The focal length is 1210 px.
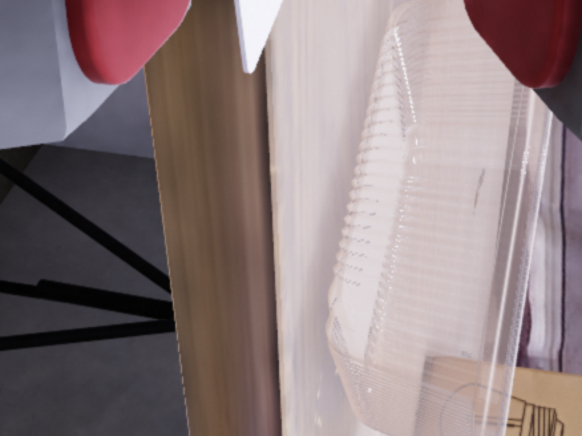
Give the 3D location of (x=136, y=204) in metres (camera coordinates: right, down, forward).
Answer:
(-0.264, -0.024, 2.079)

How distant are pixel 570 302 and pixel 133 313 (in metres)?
0.600

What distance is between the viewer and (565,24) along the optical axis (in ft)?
0.350

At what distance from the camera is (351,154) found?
30.3 centimetres

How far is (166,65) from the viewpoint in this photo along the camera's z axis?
0.711 feet

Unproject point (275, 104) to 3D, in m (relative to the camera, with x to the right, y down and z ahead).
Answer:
(-0.003, -0.021, 0.218)

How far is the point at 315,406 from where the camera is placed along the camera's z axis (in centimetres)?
31.0

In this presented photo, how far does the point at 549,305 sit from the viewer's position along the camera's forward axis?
1277mm

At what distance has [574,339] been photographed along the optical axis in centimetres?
129.1

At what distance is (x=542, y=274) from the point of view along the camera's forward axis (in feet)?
4.100

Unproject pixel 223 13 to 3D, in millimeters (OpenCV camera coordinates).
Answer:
(-11, -35, 206)

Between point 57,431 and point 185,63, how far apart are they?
61.40 inches

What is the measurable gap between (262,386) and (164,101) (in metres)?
0.077

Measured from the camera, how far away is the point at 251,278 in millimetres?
247

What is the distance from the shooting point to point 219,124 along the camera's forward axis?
0.222 meters
